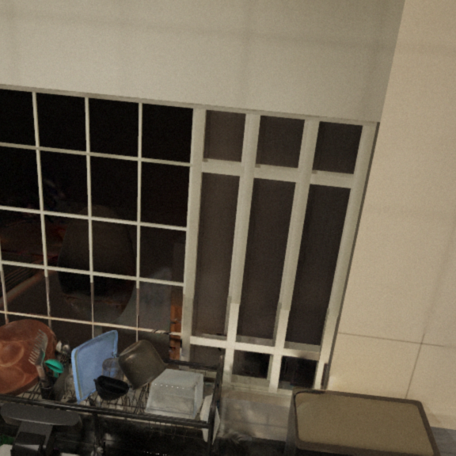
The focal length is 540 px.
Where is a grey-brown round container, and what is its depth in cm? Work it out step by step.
Location: (137, 357)
Endpoints: (124, 374), (157, 352)
Size in the image = √((157 - 124)² + (374 - 352)²) = 40 px
Actual size ≈ 11.9 cm
Depth = focal length · actual size / size in the image = 540 · 11.9 / 40 = 160.7 cm
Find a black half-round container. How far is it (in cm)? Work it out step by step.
Location: (119, 388)
Endpoints: (95, 387), (128, 387)
Size in the image = 128 - 95 = 33 px
Actual size ≈ 10.1 cm
Depth = focal length · actual size / size in the image = 540 · 10.1 / 33 = 165.3 cm
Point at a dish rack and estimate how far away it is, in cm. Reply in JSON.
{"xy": [64, 404], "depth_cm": 162.2}
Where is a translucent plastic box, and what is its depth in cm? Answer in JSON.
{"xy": [171, 393], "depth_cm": 162.7}
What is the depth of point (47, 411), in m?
1.183
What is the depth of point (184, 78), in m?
1.503
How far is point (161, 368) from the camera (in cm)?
167.9
